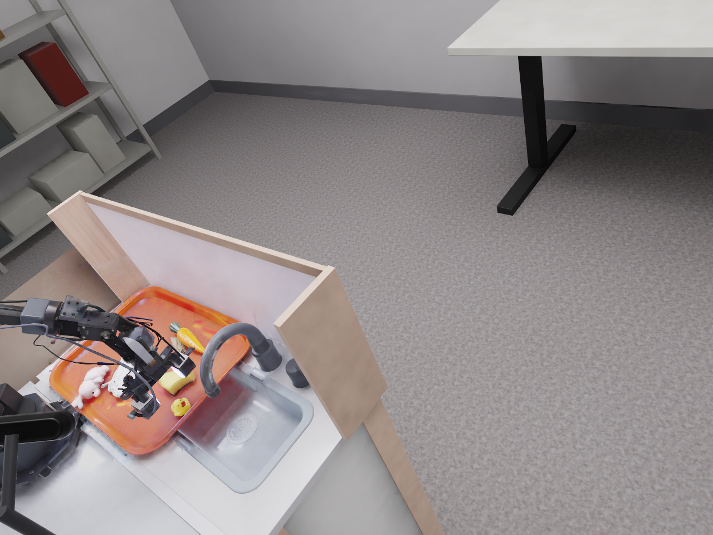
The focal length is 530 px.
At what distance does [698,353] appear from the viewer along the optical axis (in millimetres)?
1536

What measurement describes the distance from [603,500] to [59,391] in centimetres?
128.9

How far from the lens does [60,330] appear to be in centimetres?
77.7

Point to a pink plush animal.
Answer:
(99,373)

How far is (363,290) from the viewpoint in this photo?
2142 mm

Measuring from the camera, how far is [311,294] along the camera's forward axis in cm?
66.6

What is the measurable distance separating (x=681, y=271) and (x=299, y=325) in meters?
1.586

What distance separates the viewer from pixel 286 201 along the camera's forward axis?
9.219 feet

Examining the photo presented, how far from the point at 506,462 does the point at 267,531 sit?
91.9 cm

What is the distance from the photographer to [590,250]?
1.939 m

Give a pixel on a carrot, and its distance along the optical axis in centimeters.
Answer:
(184, 335), 105.4 centimeters

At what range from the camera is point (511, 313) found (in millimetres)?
1838

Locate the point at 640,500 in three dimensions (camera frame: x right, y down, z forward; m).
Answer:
(0.700, 0.575, 1.306)

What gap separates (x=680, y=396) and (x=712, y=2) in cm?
109.6

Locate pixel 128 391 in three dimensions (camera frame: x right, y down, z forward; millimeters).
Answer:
(-363, 197, 843)

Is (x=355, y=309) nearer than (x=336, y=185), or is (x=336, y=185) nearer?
(x=355, y=309)

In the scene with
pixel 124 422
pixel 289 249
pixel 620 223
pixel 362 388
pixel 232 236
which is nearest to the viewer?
pixel 362 388

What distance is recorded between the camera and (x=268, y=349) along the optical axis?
944 millimetres

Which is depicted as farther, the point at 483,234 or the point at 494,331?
the point at 483,234
